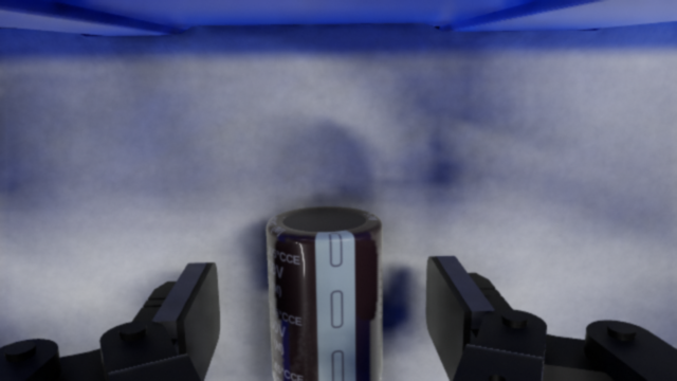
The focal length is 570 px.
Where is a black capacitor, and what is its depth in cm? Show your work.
Location: (333, 267)
Endpoints: (268, 293), (382, 293)
Size in the image = 382 − 268 = 114 px
Real size ≈ 3.0 cm
Depth = focal length × real size ÷ size in the image = 570 × 3.0 ÷ 114 = 15.0 cm
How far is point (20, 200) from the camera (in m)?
0.16
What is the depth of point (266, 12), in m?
0.11
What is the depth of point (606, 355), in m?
0.10
